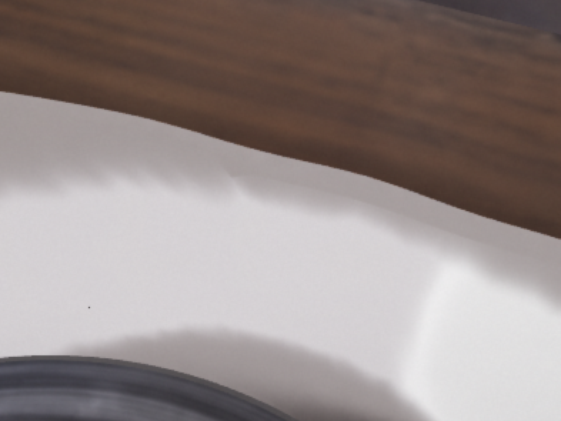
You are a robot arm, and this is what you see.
From the camera, how far is the surface at <558, 408>, in centimeters?
Around 19.9 cm.

Which is further into the scene, the surface at <60, 317> or the surface at <67, 358>?
The surface at <60, 317>, I'd say.

Check which of the surface at <276, 43> and the surface at <426, 207> is farther from the camera.
The surface at <276, 43> lies farther out.

depth of the surface at <216, 358>
Report lengths in centimeters.
21.4 cm from the camera.

Tell me the distance from the viewpoint to the surface at <193, 127>. Report lengths in centimeters.
The surface at <193, 127> sits about 24.9 cm away.

